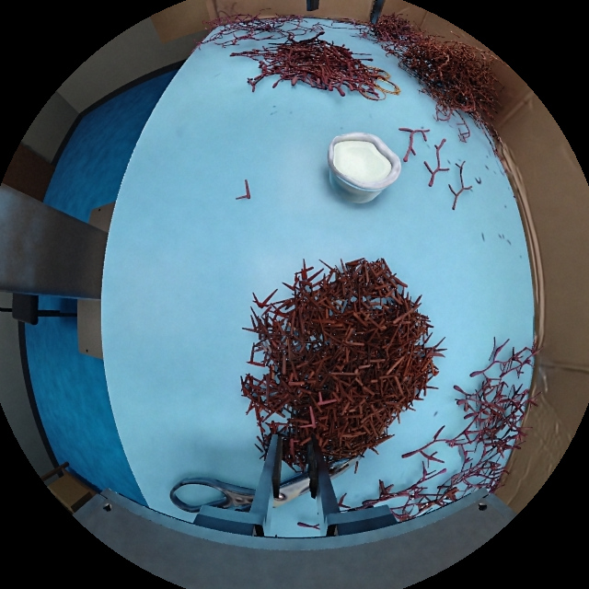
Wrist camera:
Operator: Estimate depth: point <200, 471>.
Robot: 14.5 centimetres from the camera.
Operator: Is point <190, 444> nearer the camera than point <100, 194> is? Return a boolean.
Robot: True
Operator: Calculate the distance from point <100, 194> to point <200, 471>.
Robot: Just about 172.0 centimetres.
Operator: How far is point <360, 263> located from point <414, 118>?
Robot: About 21.9 centimetres apart.
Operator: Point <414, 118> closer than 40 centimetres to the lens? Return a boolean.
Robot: True
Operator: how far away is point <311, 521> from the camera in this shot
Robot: Somewhere near 14.0 centimetres.
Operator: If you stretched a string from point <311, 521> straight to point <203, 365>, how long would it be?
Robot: Around 20.9 centimetres.
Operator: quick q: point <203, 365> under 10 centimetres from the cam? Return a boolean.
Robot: False
